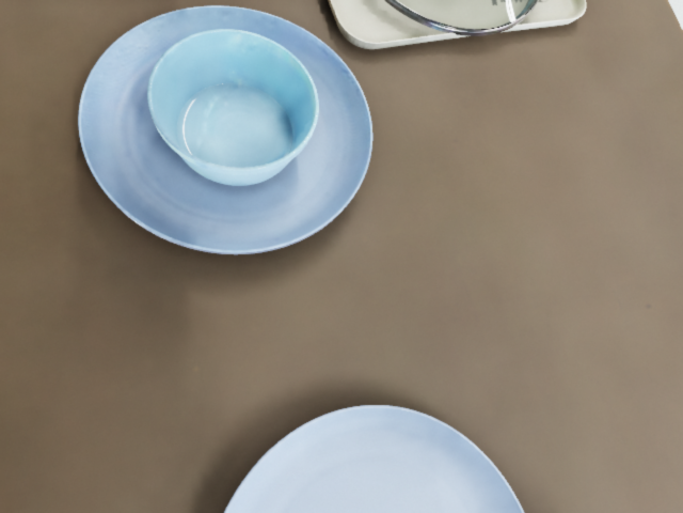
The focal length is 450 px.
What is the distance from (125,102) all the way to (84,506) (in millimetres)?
289

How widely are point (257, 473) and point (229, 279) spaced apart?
5.43 inches

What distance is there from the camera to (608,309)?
415mm

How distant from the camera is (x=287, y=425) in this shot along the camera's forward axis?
0.32m

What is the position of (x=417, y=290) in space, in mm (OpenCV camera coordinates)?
(64, 28, 378)

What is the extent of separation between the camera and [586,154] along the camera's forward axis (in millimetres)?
466

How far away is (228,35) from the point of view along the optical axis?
0.34 m

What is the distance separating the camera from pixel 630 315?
41.8 cm

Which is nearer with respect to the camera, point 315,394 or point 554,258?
point 315,394

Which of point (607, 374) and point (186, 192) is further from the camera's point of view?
point (607, 374)

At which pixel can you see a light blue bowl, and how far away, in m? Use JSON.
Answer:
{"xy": [250, 93], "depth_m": 0.383}

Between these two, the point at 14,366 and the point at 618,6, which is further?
the point at 618,6

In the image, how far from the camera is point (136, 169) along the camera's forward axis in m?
0.34

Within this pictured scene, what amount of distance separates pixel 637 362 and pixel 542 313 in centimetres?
9.9

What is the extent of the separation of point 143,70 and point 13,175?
0.420 feet

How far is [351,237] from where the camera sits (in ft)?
1.24

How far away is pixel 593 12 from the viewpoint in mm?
536

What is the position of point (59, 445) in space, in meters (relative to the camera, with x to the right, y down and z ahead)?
(-0.181, 0.121, 0.290)
